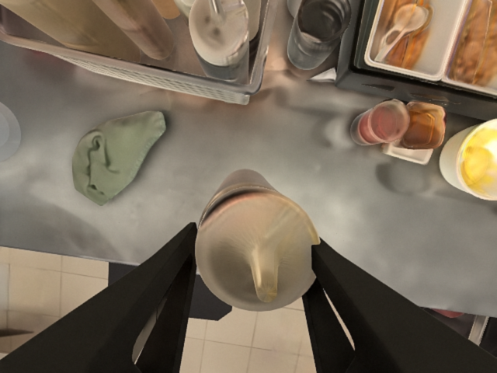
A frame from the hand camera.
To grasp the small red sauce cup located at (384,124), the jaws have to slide right.
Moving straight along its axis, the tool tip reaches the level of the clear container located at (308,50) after twenty-one centimetres.
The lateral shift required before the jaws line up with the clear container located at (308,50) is seven centimetres right.
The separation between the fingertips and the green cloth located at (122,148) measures twenty-seven centimetres.
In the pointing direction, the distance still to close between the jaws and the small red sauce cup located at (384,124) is twenty-one centimetres.
